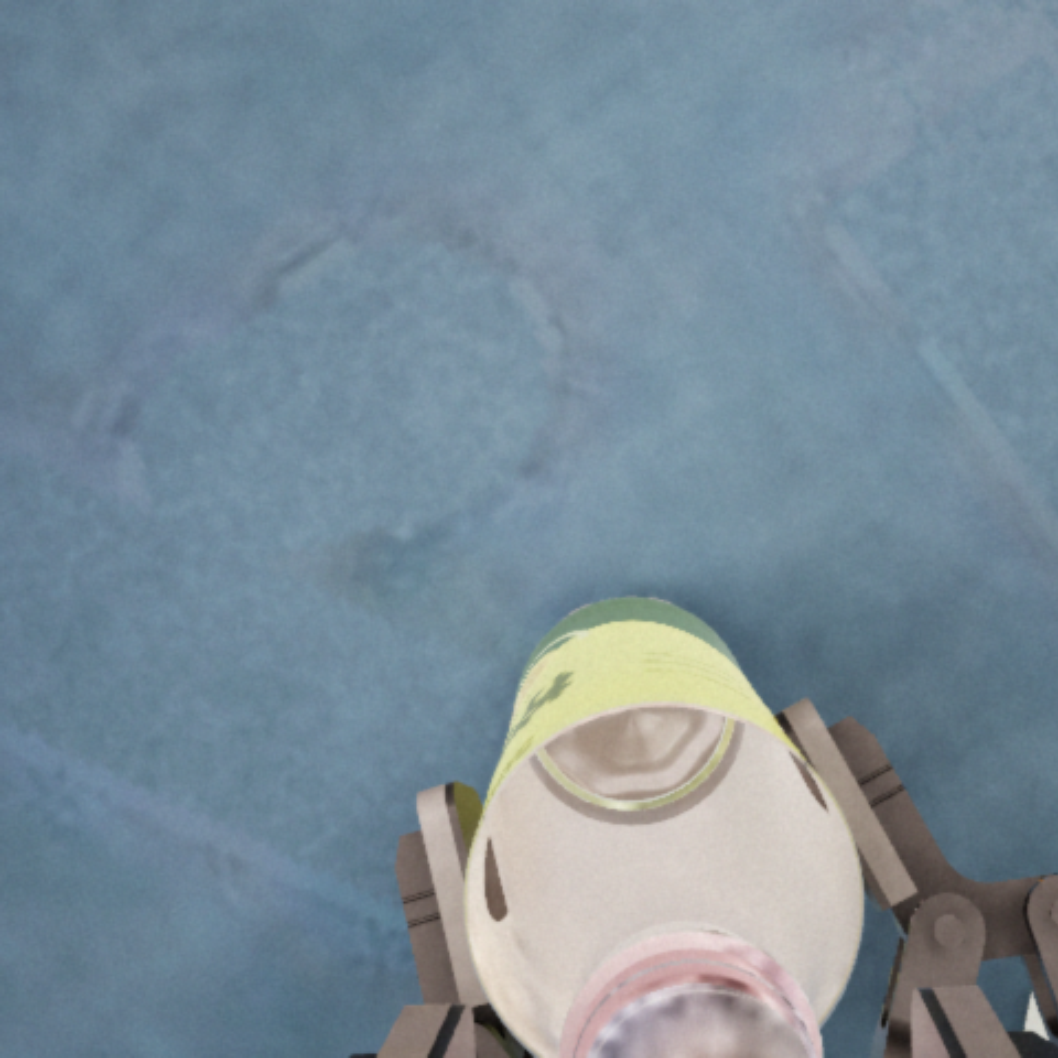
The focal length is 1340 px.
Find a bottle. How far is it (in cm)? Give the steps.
Position in the image: (633, 805)
Opposite edges: (478, 827), (848, 827)
Size in pixels = 848 − 478 = 370 px
Actual size ≈ 5.6 cm
Distance = focal length × actual size ÷ size in pixels = 1340 × 5.6 ÷ 370 = 20.3 cm
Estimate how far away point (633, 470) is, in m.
0.36
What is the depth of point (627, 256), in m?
0.36
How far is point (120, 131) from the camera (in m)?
0.35
